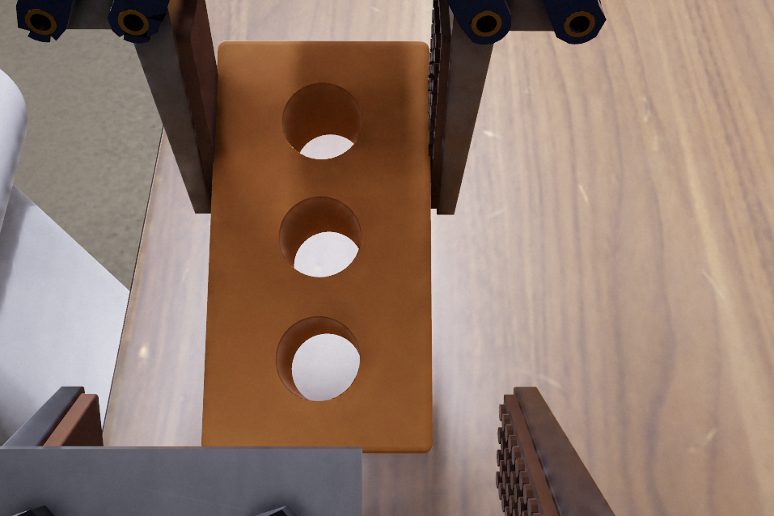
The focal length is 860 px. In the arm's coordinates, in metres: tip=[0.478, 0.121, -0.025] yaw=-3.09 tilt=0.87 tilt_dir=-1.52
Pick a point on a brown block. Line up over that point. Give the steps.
Brown block: pixel (390, 306)
Going straight down, the gripper lands at: (309, 439)
Error right in the image ≈ 0.018 m
Error up in the image ≈ 0.028 m
Image right, in the arm's axes = (cos(yaw), sin(yaw)) = (cos(-3.09), sin(-3.09)) = (-0.999, -0.052)
Image up, in the arm's axes = (-sin(yaw), cos(yaw)) = (0.052, -0.999)
Move = error right * image right + error up * image up = 0.018 * (-0.999, -0.052) + 0.028 * (0.052, -0.999) = (-0.017, -0.029) m
Target = tip + move = (0.478, 0.121) + (-0.017, -0.029) = (0.461, 0.092) m
Length of the move = sqrt((-0.017)^2 + (-0.029)^2) = 0.034 m
Lined up to begin with (within 0.02 m)? 0.034 >= 0.02, so no
